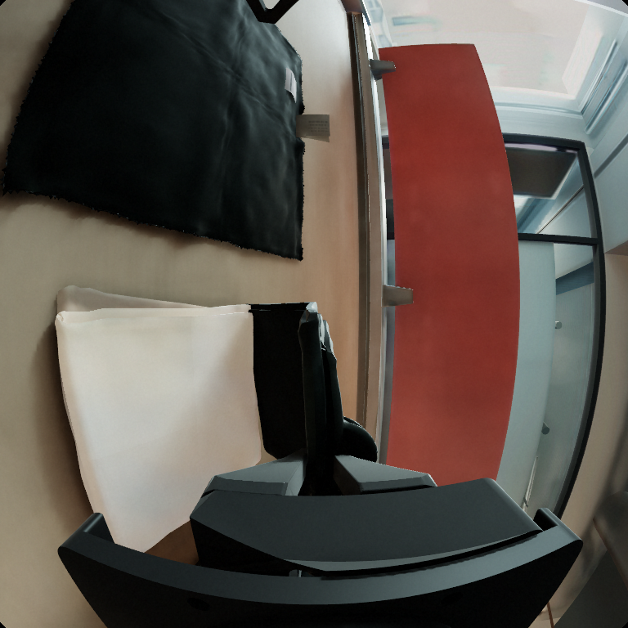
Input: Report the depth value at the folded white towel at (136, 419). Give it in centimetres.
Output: About 13 centimetres
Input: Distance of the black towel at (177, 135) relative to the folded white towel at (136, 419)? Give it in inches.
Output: About 7 inches
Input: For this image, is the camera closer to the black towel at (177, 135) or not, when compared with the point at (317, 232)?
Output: Yes
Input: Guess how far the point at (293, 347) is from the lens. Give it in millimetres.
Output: About 190 millimetres
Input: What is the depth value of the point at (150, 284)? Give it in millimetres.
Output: About 162 millimetres
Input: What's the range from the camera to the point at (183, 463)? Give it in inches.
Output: About 6 inches
